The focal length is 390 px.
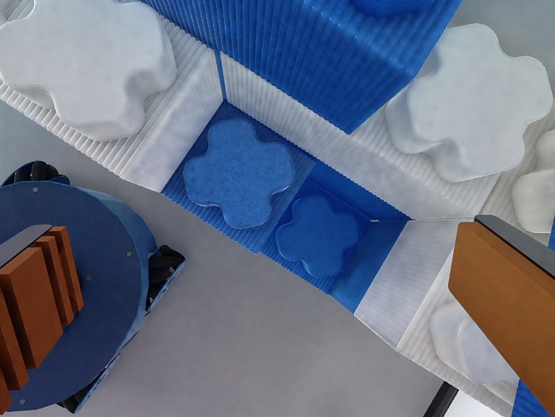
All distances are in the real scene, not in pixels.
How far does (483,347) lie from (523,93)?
225mm

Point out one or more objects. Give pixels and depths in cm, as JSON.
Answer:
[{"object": "blue block", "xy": [230, 153], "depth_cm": 46.9}, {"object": "white block", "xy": [434, 135], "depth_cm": 33.4}]

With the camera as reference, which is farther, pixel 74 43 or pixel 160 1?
pixel 160 1

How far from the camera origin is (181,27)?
1.224 feet

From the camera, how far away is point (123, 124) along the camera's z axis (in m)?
0.331

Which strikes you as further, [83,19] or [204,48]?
[204,48]

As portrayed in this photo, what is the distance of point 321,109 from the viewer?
35.9 cm

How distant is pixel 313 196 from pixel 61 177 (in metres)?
0.837

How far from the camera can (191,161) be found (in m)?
0.465

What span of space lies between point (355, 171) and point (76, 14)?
330mm

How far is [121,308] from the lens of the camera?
96.8 centimetres

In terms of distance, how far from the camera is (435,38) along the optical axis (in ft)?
0.762

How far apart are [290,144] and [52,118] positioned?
11.46 inches

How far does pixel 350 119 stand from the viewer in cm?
34.1

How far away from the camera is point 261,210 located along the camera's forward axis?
46.9cm

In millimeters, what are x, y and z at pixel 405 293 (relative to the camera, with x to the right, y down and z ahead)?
(140, 93, 425)

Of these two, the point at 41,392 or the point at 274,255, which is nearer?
the point at 274,255

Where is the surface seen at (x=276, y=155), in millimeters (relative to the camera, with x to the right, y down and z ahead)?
(-1, -65, 474)
